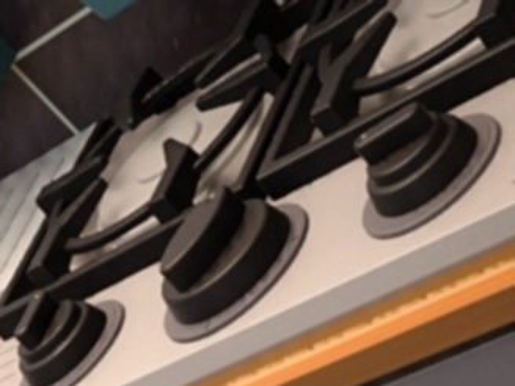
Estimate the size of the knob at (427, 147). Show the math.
True size ≈ 3.4 cm
Endpoints: (366, 186), (467, 122)
Size in pixels = √((467 − 366)² + (186 − 122)²) = 120 px
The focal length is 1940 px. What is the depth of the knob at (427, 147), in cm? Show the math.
Distance from the camera = focal length × true size / size in pixels = 1940 × 3.4 / 120 = 55.0 cm
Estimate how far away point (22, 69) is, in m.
0.886
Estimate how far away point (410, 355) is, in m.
0.544
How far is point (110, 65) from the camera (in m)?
0.867
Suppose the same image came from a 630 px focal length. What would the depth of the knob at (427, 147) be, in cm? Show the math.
Distance from the camera = focal length × true size / size in pixels = 630 × 3.4 / 120 = 17.9 cm
